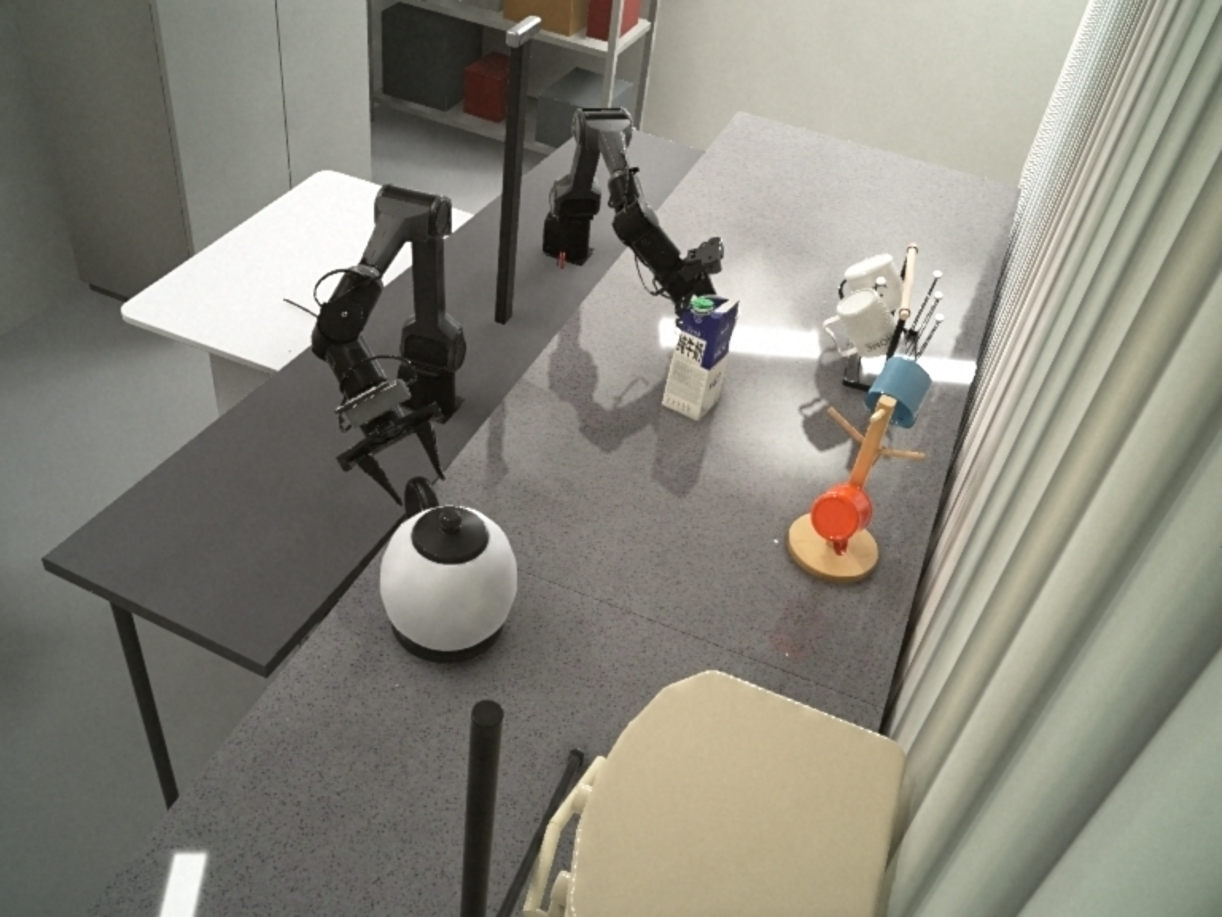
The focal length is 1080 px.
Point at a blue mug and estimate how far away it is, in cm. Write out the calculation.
Position in the image: (909, 390)
Opposite edges: (878, 377), (921, 404)
Size in the image = √((921 - 878)² + (404 - 377)²) = 51 px
Real size ≈ 6.6 cm
Depth = focal length · real size / size in the image = 1080 · 6.6 / 51 = 139.8 cm
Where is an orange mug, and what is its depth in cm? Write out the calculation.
Position in the image: (831, 511)
Opposite edges: (822, 495), (859, 531)
Size in the image = √((859 - 822)² + (531 - 495)²) = 52 px
Real size ≈ 6.8 cm
Depth = focal length · real size / size in the image = 1080 · 6.8 / 52 = 141.2 cm
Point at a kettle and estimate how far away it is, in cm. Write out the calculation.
Position in the image: (451, 605)
Opposite edges: (383, 555), (513, 597)
Size in the image = √((513 - 383)² + (597 - 555)²) = 137 px
Real size ≈ 16.7 cm
Depth = focal length · real size / size in the image = 1080 · 16.7 / 137 = 131.6 cm
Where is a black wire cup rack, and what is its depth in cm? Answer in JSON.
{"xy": [902, 312], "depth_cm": 179.6}
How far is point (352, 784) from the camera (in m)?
1.224
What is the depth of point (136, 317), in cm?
196.0
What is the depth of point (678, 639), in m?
1.440
